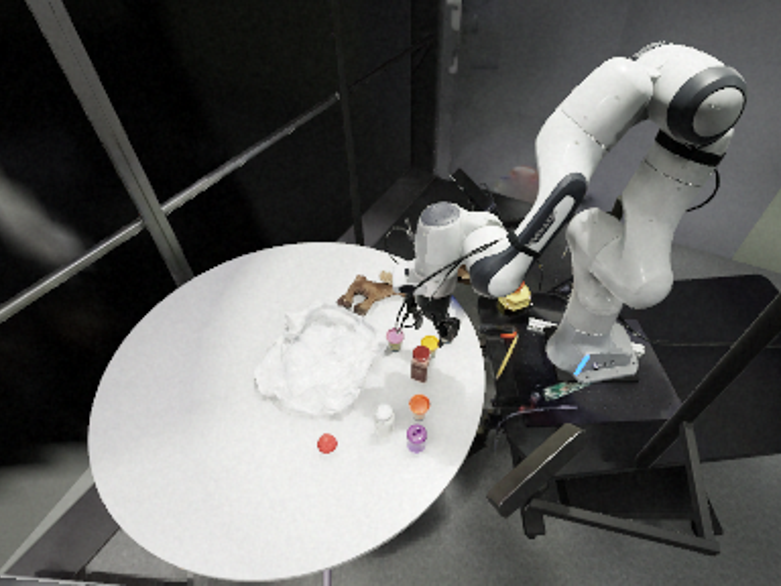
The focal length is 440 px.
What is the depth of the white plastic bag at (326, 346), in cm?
119.1
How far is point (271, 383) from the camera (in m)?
1.107
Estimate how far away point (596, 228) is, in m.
0.906
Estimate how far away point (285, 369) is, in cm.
116.9
